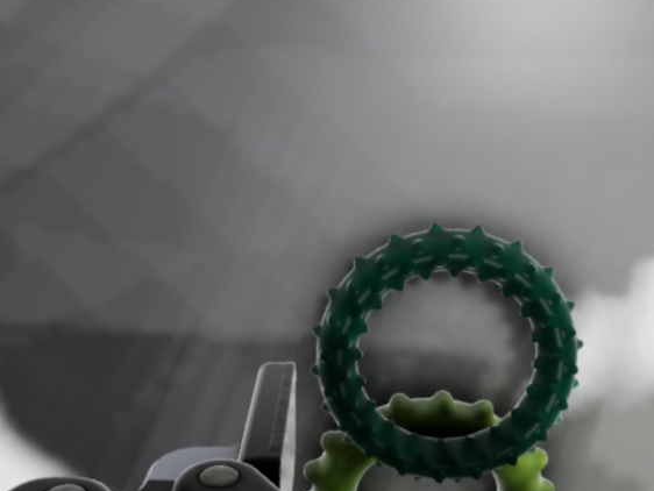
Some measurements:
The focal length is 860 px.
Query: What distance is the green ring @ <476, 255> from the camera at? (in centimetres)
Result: 19.1
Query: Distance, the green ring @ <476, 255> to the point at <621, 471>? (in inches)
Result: 3.3
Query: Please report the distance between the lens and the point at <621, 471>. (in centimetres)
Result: 23.0
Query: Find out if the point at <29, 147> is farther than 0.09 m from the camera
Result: Yes
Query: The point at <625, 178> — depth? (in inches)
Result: 7.6
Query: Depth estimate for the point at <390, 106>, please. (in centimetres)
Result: 18.6
